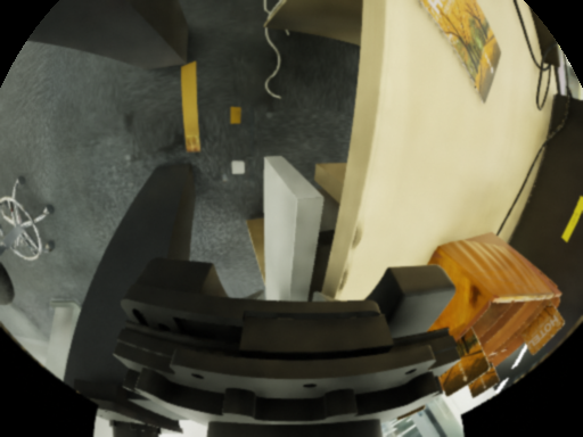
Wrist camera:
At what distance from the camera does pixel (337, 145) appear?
Roughly 88.7 centimetres.

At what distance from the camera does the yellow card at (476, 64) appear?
Roughly 7.0 centimetres.

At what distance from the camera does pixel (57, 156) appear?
Roughly 48.6 centimetres.

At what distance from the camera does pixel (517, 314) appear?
Roughly 12.2 centimetres.

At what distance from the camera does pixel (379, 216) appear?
Roughly 10.4 centimetres.

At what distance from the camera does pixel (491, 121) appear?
Roughly 9.9 centimetres.

